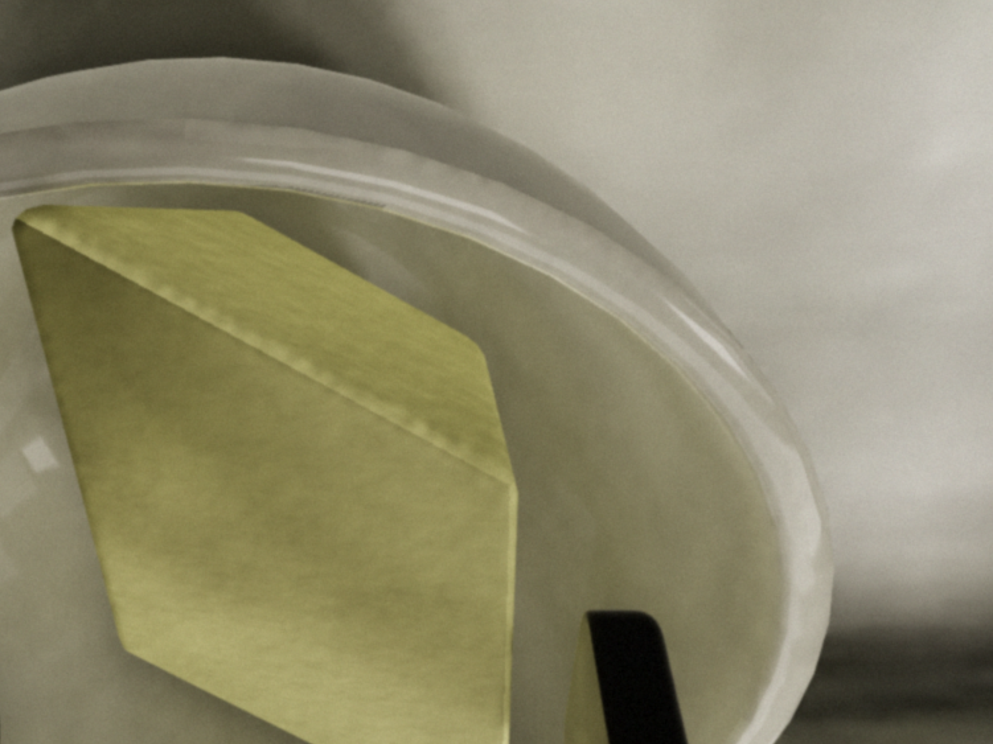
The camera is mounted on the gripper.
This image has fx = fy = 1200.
What forward advance puts the fingertips level with the point at (78, 28)?
a. 0.261 meters
b. 0.092 meters
c. 0.155 meters
d. 0.055 meters
Answer: d
Tell me whether the jaws would still fall short of the point at (987, 719) once pushed 0.022 meters along their axis.
a. No
b. Yes
Answer: b
Left/right offset of the point at (78, 28) with respect to the end effector?
a. 0.023 meters to the left
b. 0.023 meters to the right
Answer: a
If the gripper were to line up with the point at (987, 719), would it shift left or right?
a. left
b. right
Answer: b
